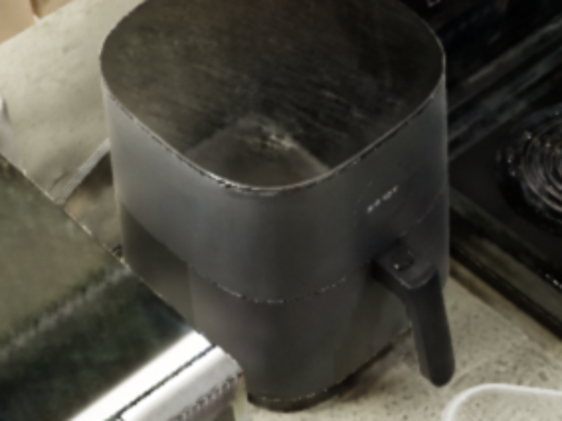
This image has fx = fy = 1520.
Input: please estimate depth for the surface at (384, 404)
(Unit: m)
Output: 1.38 meters, roughly.
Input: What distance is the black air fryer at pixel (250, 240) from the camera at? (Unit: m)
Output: Looks like 1.22 meters.
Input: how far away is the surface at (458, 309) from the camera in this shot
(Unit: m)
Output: The camera is 1.45 meters from the surface at (458, 309).
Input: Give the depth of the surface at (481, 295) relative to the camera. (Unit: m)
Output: Around 1.46 meters.
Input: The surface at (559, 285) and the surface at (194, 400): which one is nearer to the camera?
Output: The closer one is the surface at (194, 400).
